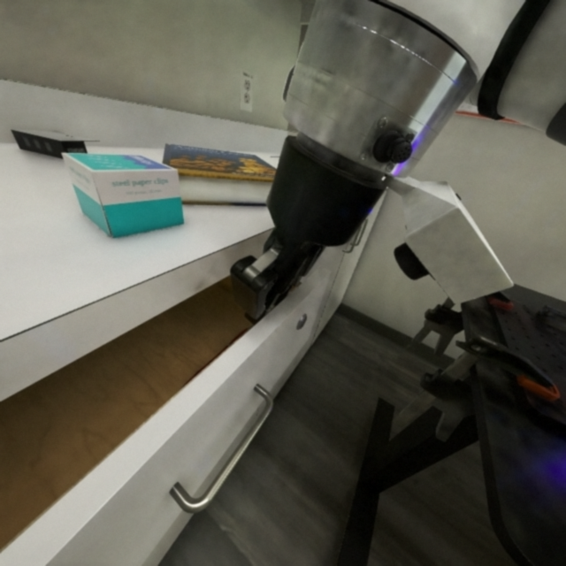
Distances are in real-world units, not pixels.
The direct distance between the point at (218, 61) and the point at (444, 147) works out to 0.888 metres.
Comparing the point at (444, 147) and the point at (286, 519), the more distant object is the point at (444, 147).
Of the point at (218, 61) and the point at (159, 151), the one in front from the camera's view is the point at (159, 151).
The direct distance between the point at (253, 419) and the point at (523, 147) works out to 1.309 metres.
